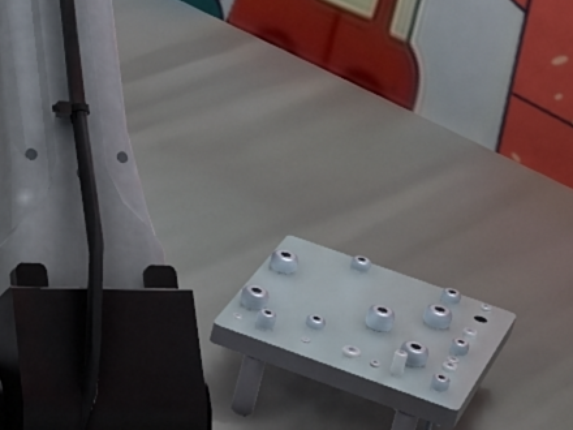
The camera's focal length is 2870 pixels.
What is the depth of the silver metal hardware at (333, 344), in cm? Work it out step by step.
Physical size ≈ 11.5 cm
Opposite edges: (221, 312), (477, 387)
Size in the image = √((477 − 221)² + (387 − 312)²) = 267 px
Distance from the camera = focal length × physical size ÷ size in the image = 2870 × 11.5 ÷ 267 = 123.6 cm
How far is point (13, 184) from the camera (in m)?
0.97
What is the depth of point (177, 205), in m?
1.45
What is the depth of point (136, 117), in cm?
154.1
